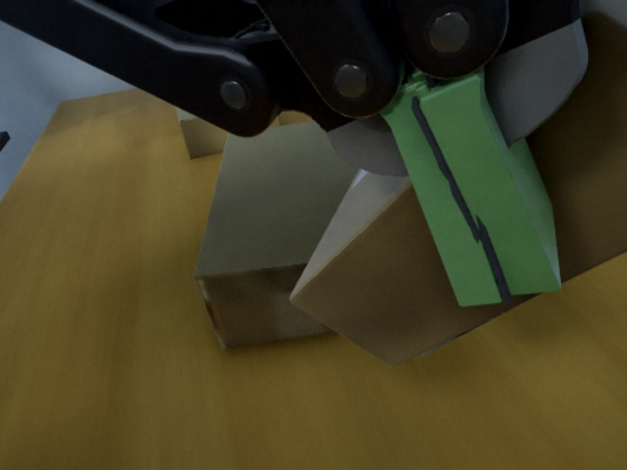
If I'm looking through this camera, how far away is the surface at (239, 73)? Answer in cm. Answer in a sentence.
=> It's roughly 6 cm from the lens.
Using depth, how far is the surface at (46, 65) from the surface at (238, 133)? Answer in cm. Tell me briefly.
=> Just about 83 cm.
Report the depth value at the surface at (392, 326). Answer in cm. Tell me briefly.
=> Depth: 12 cm.
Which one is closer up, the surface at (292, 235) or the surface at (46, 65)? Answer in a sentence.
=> The surface at (292, 235) sits closer.
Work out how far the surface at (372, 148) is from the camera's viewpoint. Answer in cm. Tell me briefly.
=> Estimated at 7 cm.
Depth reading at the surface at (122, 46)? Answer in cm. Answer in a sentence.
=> It's about 6 cm away.
